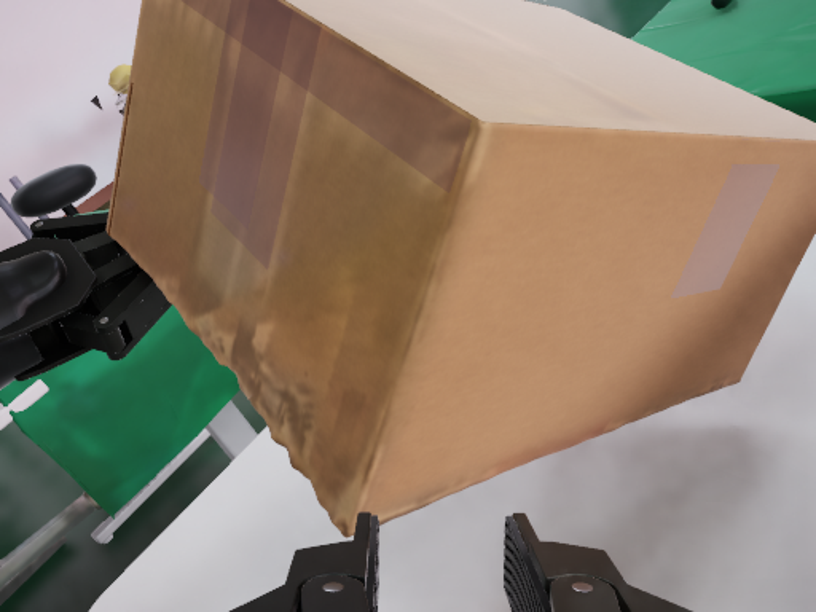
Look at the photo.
Is the spot at pixel <153, 180> located at the right of the gripper, in this picture?
No.
What vertical correction in the tool frame aligns the tool tip with the spot at pixel <517, 235>, in inches?
3.1 in up.
What's the along-axis gap between the gripper tips and the spot at pixel <418, 389>, in inches?
3.2 in.
Compute the distance along the gripper's forward axis from the finger tips to the spot at pixel <153, 180>. Give it in inches.
8.0 in.
Operator question: how far should I jog the arm left/right and up/down to center on the spot at pixel <418, 389>, in inches?
0.1 in to the left / 1.0 in up.
Left of the end effector or right of it, where's the spot at pixel <517, 235>?
Right.
Along the gripper's pointing direction, how far is the fingertip plane from the spot at pixel <517, 235>, in inches?
3.0 in.
The spot at pixel <153, 180>: how far above or below the gripper axis, as the wrist camera sees it, in inches?
4.2 in up.
